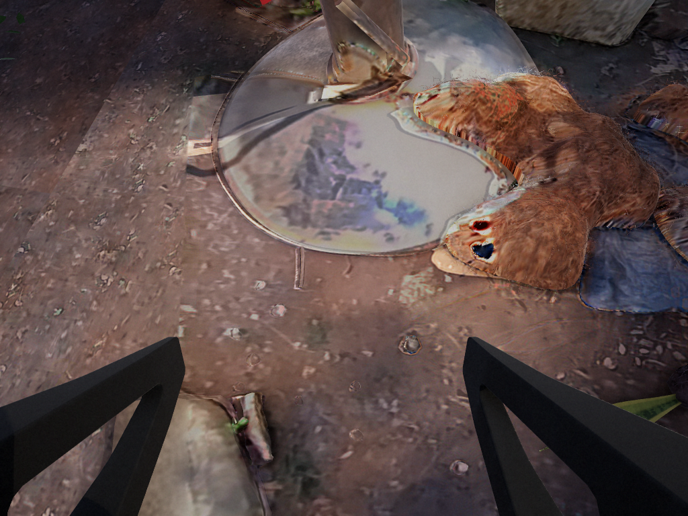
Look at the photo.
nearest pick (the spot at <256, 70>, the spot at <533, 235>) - The spot at <533, 235>
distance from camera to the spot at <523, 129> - 521 millimeters
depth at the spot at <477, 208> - 507 millimeters
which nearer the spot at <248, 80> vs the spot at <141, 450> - The spot at <141, 450>
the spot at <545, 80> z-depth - 504 millimeters
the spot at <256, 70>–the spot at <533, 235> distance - 566 millimeters
